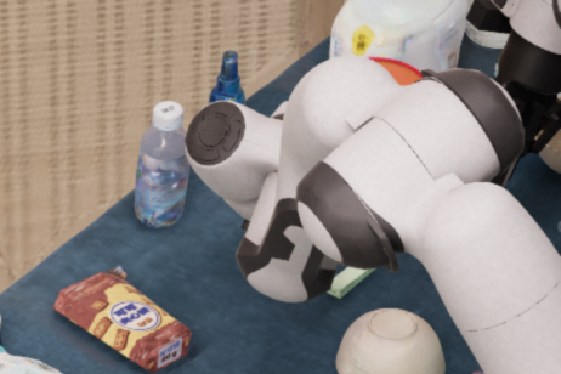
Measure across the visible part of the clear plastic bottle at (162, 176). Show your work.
Real size ≈ 5.7 cm
Endpoints: (136, 175), (188, 177)
Size in pixels = √((188 - 136)² + (177 - 175)²) = 52 px
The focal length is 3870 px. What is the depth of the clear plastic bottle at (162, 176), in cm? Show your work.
Distance = focal length · real size / size in pixels = 3870 · 5.7 / 52 = 424.2 cm
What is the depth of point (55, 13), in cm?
495.0
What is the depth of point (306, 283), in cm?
382.0
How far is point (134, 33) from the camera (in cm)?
498.4
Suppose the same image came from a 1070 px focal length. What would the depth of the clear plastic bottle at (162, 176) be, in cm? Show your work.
Distance = focal length · real size / size in pixels = 1070 · 5.7 / 52 = 117.3 cm
